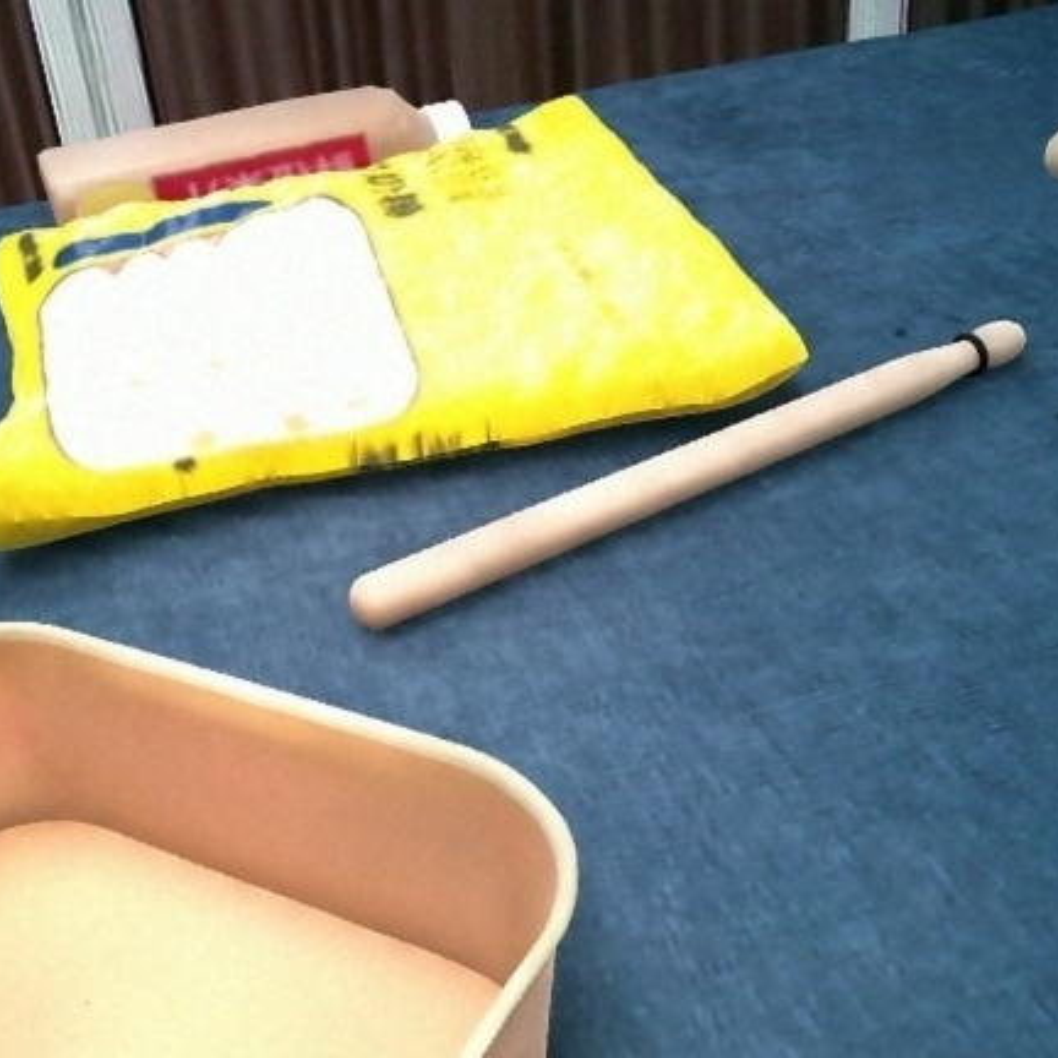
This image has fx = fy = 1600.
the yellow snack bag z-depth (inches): 19.6
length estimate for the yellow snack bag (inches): 8.7
